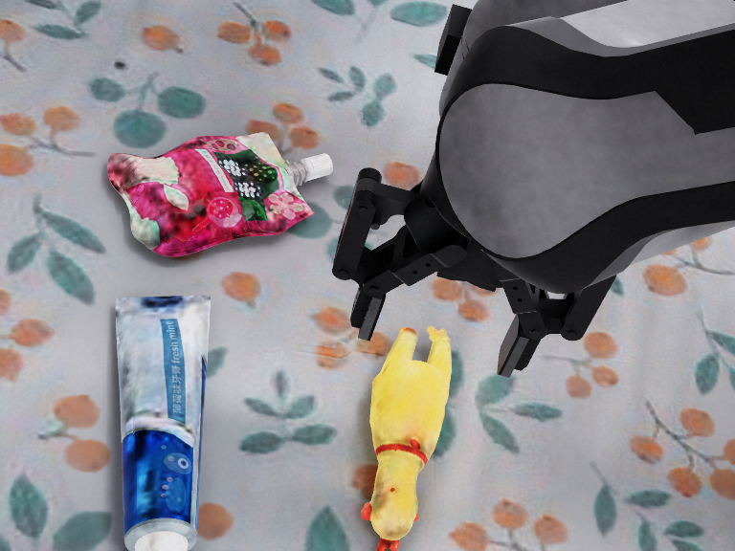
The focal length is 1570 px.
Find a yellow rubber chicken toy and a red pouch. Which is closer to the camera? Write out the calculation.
Yellow rubber chicken toy: pixel (417, 429), depth ≈ 89.5 cm
Red pouch: pixel (171, 187), depth ≈ 98.6 cm
Compare the depths: 89.5 < 98.6
Closer: yellow rubber chicken toy
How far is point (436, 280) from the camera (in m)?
1.02
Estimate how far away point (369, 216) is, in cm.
77.7
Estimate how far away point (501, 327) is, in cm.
100.2
